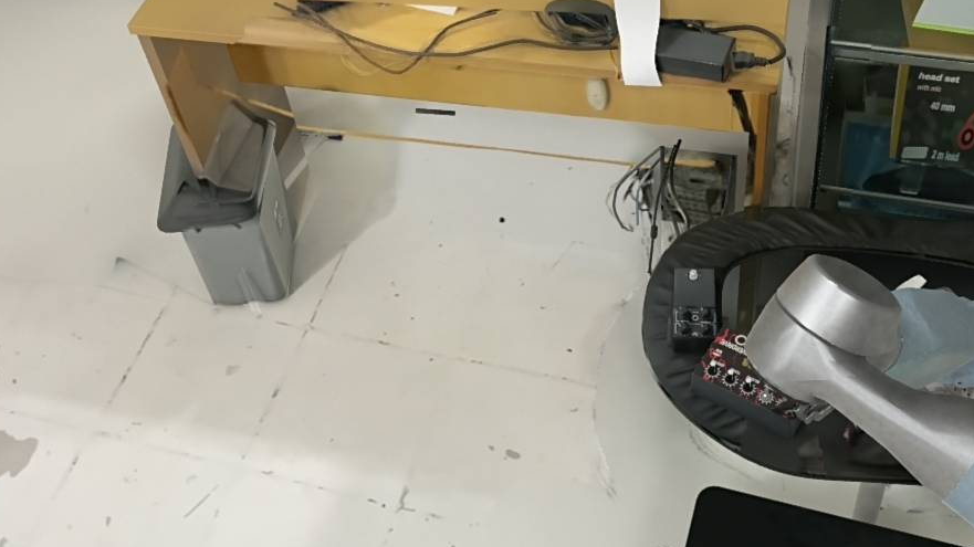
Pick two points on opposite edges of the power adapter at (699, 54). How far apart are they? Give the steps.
Real size: about 13.8 cm
Edge pixels: (655, 44), (754, 67)
Size in the image = sqrt((754 - 655)^2 + (67 - 44)^2) = 102 px
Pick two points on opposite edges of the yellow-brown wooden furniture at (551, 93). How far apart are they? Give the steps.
Real size: about 77.3 cm
Edge pixels: (231, 61), (730, 111)
Size in the image = sqrt((730 - 231)^2 + (111 - 61)^2) = 501 px
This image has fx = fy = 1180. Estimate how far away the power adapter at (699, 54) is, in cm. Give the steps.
Distance = focal length * real size / size in the image = 1180 * 13.8 / 102 = 159.6 cm
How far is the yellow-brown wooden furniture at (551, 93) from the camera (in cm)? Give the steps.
Distance = focal length * real size / size in the image = 1180 * 77.3 / 501 = 182.1 cm
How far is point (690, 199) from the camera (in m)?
2.242
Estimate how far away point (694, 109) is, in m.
1.673
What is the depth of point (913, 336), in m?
1.098
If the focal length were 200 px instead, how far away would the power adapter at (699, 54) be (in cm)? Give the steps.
Distance = focal length * real size / size in the image = 200 * 13.8 / 102 = 27.1 cm
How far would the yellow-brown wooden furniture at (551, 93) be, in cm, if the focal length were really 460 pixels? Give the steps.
Distance = focal length * real size / size in the image = 460 * 77.3 / 501 = 71.0 cm
